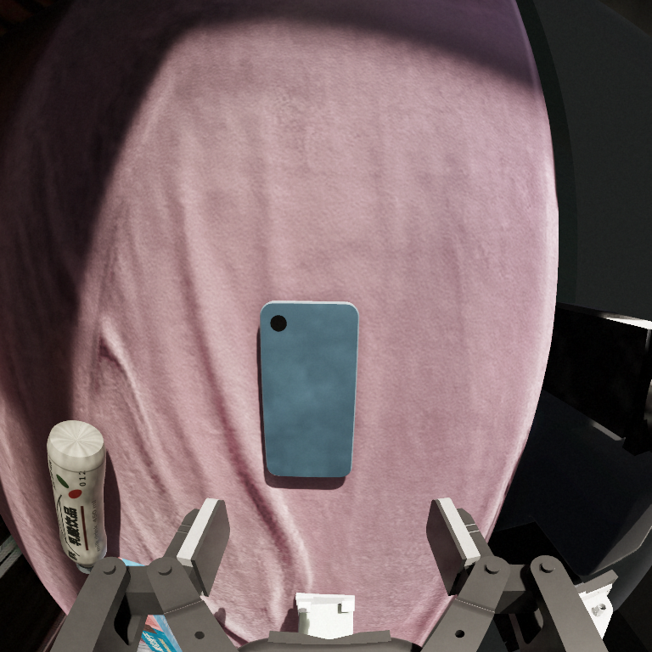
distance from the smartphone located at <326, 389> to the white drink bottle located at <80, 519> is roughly 28.4 cm
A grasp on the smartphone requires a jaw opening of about 7.1 cm.
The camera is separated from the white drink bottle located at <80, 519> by 21.8 cm.
